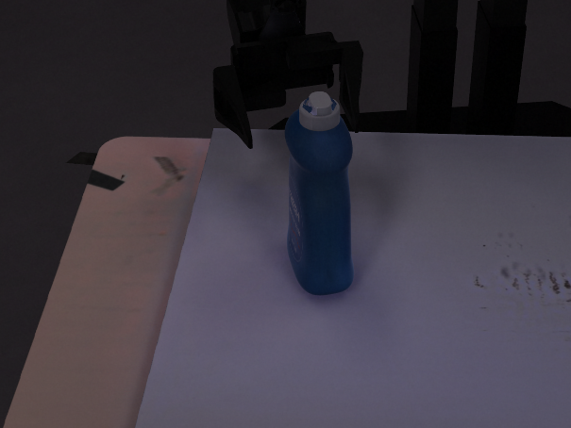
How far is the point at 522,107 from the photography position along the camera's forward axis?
1972 mm

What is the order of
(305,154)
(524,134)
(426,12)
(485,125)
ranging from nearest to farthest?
1. (305,154)
2. (426,12)
3. (485,125)
4. (524,134)

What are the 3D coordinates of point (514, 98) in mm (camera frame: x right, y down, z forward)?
(325, -164, 1565)

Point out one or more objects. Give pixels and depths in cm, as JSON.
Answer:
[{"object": "blue plastic bottle", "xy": [311, 191], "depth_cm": 92.5}]

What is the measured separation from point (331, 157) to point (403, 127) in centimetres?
104.9

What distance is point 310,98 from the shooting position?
0.902 meters

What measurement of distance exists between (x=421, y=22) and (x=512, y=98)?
182mm

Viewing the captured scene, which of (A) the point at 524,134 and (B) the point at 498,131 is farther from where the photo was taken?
(A) the point at 524,134

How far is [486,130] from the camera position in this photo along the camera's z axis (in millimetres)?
1596

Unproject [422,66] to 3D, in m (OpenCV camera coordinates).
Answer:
(0.189, -0.204, 1.521)

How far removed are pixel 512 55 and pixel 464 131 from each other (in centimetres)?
40.4

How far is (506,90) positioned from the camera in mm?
1556

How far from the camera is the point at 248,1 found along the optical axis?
3.647 ft

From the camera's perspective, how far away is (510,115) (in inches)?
62.31

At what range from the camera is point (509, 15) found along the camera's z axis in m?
1.483

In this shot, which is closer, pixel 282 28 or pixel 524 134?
pixel 282 28

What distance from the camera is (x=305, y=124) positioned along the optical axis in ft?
2.976

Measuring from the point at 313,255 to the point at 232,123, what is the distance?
17.4 centimetres
